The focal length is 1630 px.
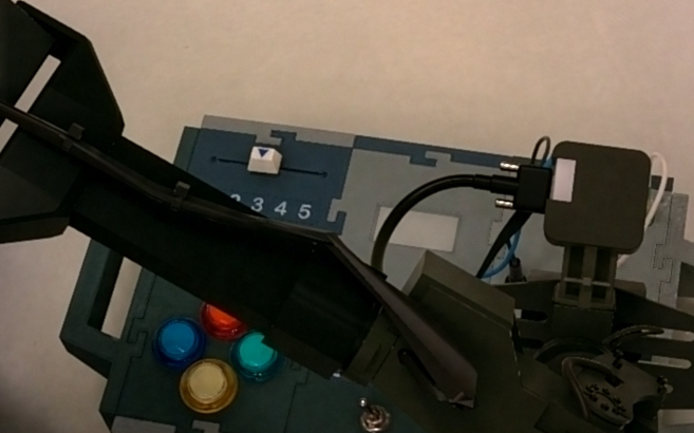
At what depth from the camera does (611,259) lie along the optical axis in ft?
2.51

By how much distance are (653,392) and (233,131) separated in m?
0.39

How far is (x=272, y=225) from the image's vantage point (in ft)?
2.22

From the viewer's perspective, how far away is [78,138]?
26.38 inches

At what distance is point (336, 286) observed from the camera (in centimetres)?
68.9

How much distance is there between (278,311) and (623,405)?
0.15 m

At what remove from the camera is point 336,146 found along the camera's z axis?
1.03 metres

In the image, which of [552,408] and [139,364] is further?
[139,364]

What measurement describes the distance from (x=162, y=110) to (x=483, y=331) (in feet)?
1.75

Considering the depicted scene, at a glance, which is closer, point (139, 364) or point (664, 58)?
point (139, 364)

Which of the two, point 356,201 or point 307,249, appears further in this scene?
point 356,201

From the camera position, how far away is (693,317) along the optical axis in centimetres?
80.1

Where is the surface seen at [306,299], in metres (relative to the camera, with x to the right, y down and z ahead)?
(-0.017, 0.035, 0.684)

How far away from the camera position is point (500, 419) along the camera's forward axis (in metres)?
0.69

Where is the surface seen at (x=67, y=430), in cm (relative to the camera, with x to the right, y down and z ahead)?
(-17.8, 13.6, 104.2)

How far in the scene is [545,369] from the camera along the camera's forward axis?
71.2 centimetres

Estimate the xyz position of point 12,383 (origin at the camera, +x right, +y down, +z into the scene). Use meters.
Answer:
(-0.217, 0.108, 1.061)

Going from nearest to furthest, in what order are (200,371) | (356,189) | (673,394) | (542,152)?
1. (673,394)
2. (200,371)
3. (356,189)
4. (542,152)

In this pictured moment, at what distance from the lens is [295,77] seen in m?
1.16

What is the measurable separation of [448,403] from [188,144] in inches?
16.45

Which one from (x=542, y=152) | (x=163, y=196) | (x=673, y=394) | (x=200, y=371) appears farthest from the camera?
(x=542, y=152)

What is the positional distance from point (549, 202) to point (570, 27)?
1.387 ft

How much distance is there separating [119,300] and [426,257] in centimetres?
43.5
